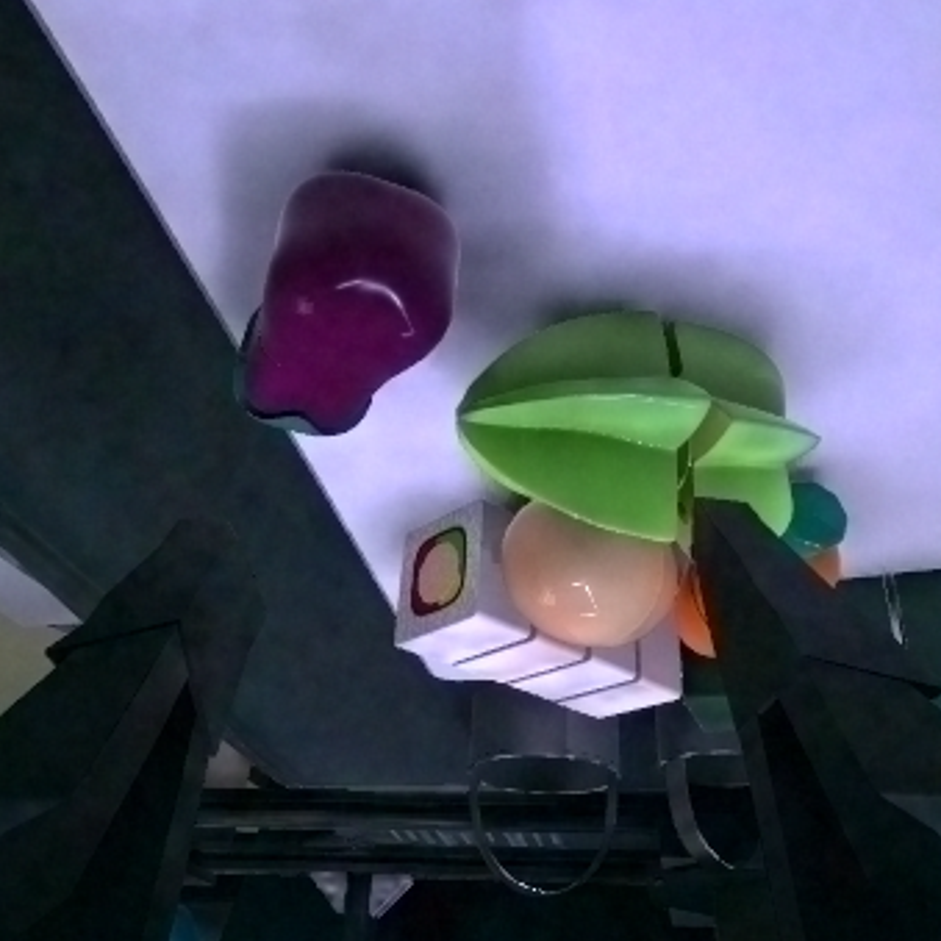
1. How much distance separates the camera from the purple eggplant located at (365, 315)? [cm] Round it. Answer in JSON.
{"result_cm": 18}
2. How wide is the purple eggplant located at (365, 315), for grasping purposes? [cm] Round it. Answer in JSON.
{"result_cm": 3}
